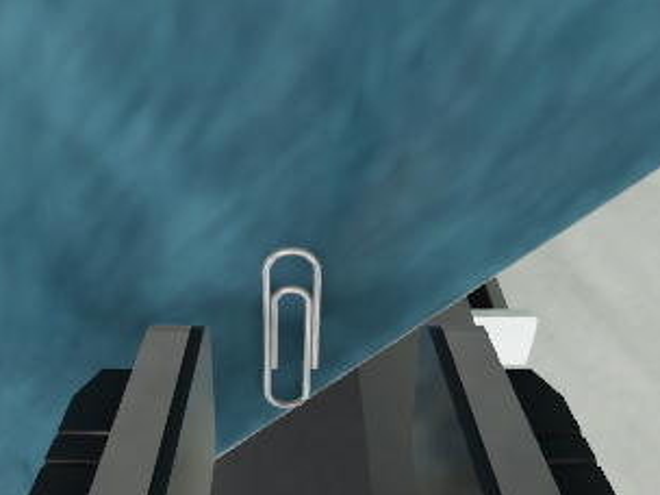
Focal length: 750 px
[INFO] depth reading for the loose silver paperclip near 268,333 (cm): 10.1
[INFO] real distance point 318,483 to the loose silver paperclip near 268,333 (cm): 20.0
[INFO] viewer distance to point 300,224 (cm): 9.3
[INFO] est. distance point 187,198 to point 51,233 (cm): 1.8
[INFO] point 318,483 distance to camera (cm): 28.5
[INFO] point 532,46 depth (from camera) (cm): 8.1
